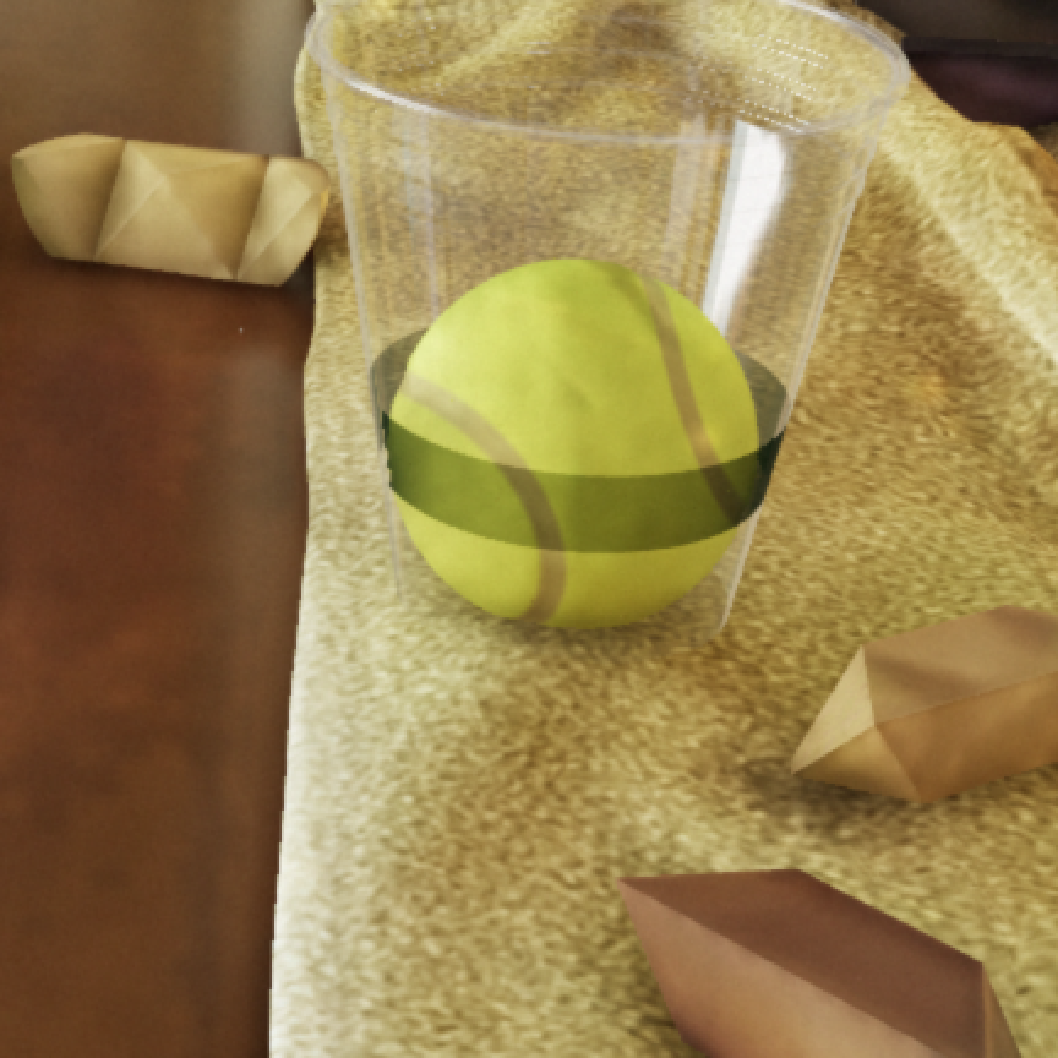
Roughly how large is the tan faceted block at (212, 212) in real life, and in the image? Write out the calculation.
Real span: about 7.2 cm
Opposite edges: (17, 191), (320, 225)
Span in the image = sqrt((320 - 17)^2 + (225 - 191)^2) = 305 px
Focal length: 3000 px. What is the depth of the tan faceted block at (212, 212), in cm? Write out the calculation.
Depth = focal length * real span / span in the image = 3000 * 7.2 / 305 = 70.8 cm
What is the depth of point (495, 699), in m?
0.49
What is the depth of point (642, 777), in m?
0.48
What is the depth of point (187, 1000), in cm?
43.3
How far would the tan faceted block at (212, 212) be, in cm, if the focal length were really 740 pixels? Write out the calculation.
Depth = focal length * real span / span in the image = 740 * 7.2 / 305 = 17.5 cm
